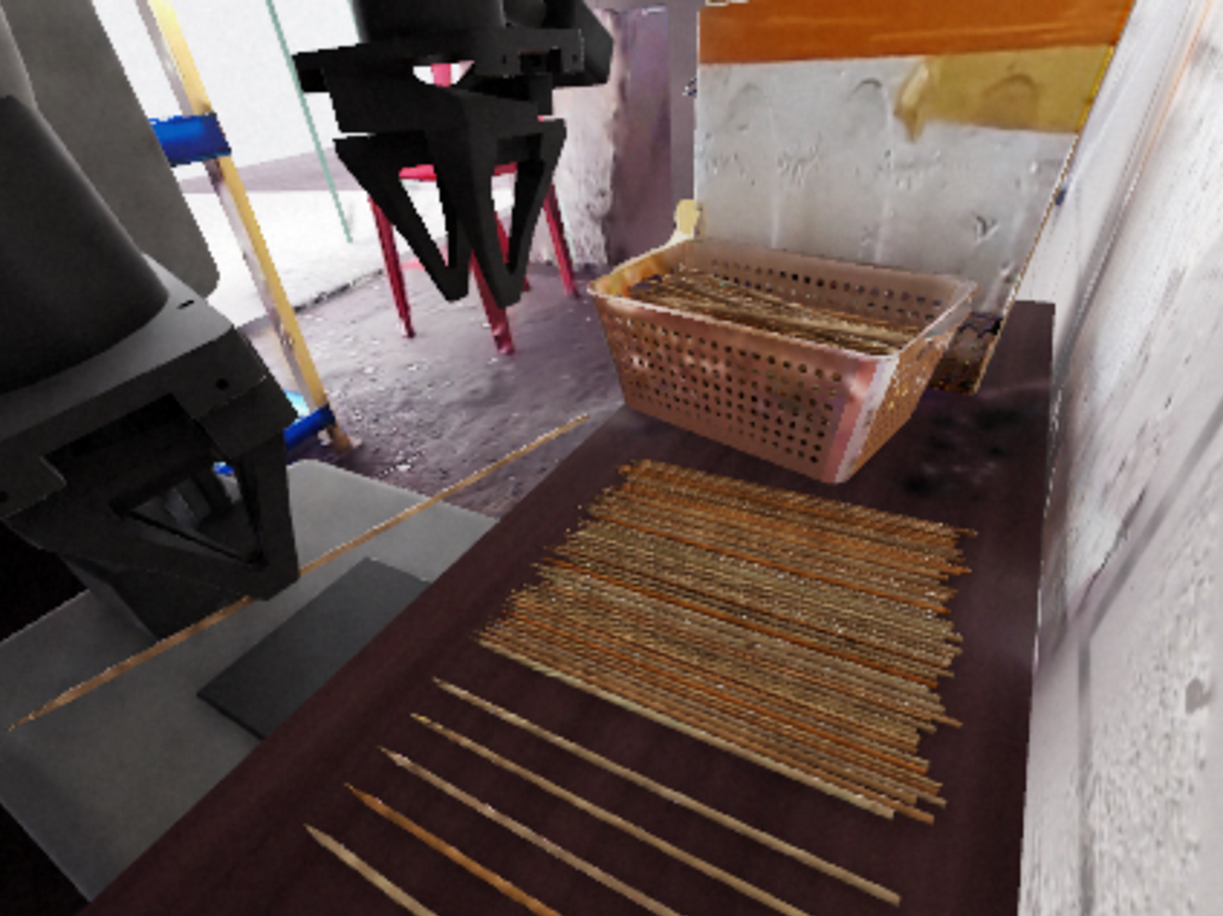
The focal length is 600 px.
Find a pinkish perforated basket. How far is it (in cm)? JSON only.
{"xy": [865, 397], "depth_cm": 36.3}
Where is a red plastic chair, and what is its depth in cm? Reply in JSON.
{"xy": [377, 215], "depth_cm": 152.9}
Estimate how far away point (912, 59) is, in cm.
40.1
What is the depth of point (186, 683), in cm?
54.7
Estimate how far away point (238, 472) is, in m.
0.199
